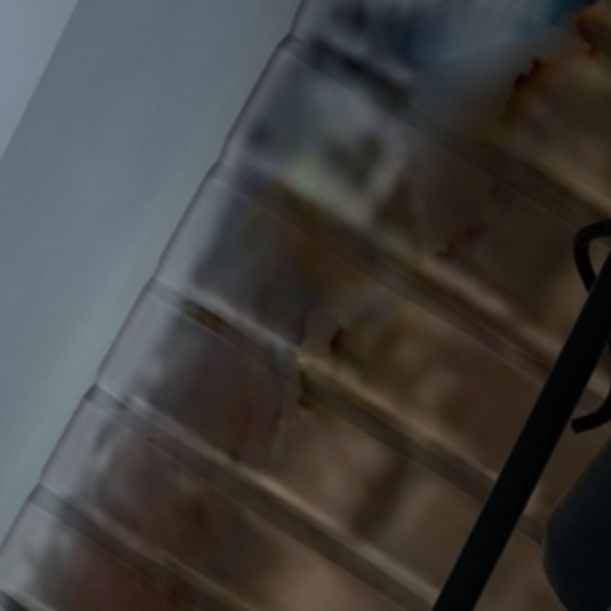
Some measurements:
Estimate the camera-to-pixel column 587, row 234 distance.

11.6 inches

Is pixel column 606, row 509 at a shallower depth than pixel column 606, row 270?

yes

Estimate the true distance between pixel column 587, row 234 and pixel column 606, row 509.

5.7 inches

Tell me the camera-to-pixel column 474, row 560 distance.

11.9 inches

